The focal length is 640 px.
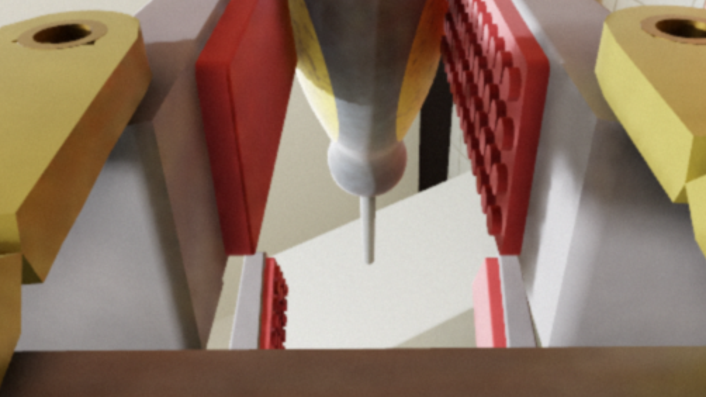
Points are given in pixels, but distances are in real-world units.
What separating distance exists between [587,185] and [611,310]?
1.2 cm

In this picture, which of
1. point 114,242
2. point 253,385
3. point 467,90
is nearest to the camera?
point 253,385

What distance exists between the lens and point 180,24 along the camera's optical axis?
6.1cm

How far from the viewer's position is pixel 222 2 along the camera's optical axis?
6.7 centimetres

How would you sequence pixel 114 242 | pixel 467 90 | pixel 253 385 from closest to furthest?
pixel 253 385
pixel 114 242
pixel 467 90

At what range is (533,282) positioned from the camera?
0.199ft

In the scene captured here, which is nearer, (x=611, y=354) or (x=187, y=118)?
(x=611, y=354)

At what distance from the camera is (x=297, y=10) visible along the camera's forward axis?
96 mm

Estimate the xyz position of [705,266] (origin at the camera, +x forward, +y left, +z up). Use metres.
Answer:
(0.049, -0.027, -0.005)

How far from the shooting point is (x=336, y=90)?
0.344 feet

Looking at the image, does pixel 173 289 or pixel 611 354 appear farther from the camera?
pixel 173 289

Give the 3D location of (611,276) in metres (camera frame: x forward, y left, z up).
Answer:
(0.050, -0.020, -0.006)

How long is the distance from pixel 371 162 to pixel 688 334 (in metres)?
0.097

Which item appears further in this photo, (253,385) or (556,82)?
(556,82)

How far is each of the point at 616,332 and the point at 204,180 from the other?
3.8 centimetres

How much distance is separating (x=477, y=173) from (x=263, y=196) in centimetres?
2.5

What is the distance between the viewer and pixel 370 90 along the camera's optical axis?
10.2cm

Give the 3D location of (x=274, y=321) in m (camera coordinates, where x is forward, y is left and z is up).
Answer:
(0.144, 0.017, -0.028)

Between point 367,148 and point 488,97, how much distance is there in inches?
2.40

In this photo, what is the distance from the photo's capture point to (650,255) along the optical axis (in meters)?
0.049

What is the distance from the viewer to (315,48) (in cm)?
9.8

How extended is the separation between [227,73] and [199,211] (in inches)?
0.48

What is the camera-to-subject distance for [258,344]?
0.139m
